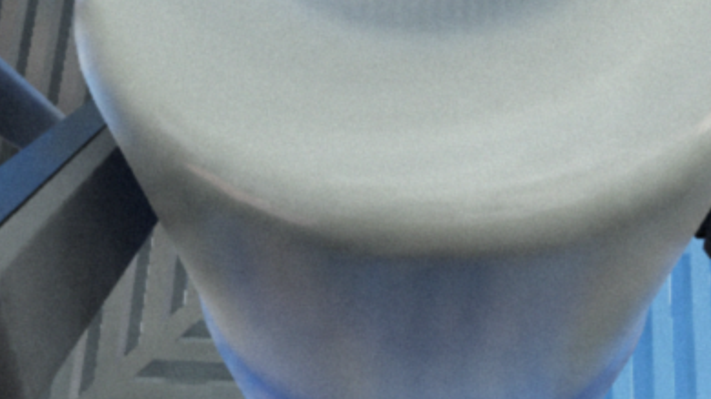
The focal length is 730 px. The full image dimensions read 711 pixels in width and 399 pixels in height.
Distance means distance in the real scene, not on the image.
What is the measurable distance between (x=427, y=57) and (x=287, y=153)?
0.47 inches

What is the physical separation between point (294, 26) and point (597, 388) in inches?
2.23

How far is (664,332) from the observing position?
29.6 cm

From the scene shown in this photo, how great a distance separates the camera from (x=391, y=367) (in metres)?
0.060

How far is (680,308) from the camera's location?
0.302 meters

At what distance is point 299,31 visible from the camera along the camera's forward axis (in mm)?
51

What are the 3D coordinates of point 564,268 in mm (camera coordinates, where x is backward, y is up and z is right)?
(-47, -5, 14)

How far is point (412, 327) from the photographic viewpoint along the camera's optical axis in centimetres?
5.3

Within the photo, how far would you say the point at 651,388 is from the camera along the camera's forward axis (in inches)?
11.53

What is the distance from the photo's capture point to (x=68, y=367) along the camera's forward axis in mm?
313

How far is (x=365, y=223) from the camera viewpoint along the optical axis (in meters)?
0.045

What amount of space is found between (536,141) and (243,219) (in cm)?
1.9

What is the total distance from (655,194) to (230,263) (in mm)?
30

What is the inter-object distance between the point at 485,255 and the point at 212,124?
0.062 ft

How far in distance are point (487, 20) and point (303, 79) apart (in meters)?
0.014

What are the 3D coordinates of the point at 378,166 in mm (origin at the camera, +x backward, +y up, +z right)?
(-44, 2, 1)

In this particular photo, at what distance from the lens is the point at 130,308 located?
1.053 ft

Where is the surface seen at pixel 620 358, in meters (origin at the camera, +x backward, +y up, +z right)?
(-0.085, -0.019, 0.031)
